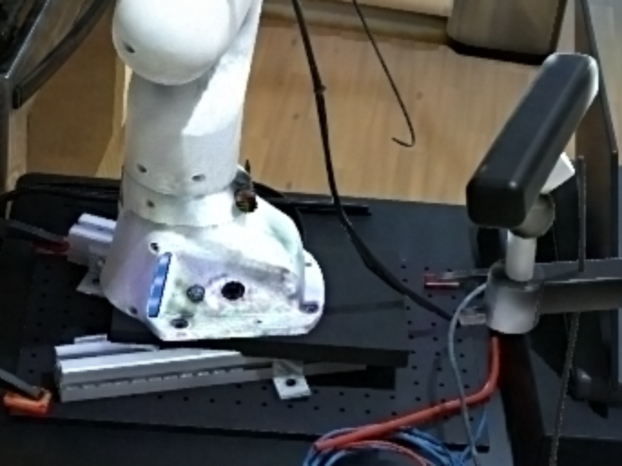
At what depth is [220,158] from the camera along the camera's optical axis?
5.705 feet

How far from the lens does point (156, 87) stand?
1718 millimetres

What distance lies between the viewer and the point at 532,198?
101.6cm

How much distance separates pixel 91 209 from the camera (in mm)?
2081

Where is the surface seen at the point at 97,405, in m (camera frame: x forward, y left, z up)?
(1.784, 0.205, -0.165)

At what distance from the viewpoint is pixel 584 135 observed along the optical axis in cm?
189.3

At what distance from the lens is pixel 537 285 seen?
111.6cm

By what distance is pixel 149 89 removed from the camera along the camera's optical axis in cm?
172.0

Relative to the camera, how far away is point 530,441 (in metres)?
1.754

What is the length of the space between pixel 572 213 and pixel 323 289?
291mm

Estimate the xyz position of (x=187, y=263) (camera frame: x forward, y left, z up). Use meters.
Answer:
(1.776, 0.118, -0.029)

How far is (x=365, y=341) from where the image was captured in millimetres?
1820

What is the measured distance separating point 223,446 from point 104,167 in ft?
3.796

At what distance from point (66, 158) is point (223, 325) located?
773mm

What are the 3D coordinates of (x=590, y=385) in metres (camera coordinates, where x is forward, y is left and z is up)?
(1.733, -0.259, -0.141)
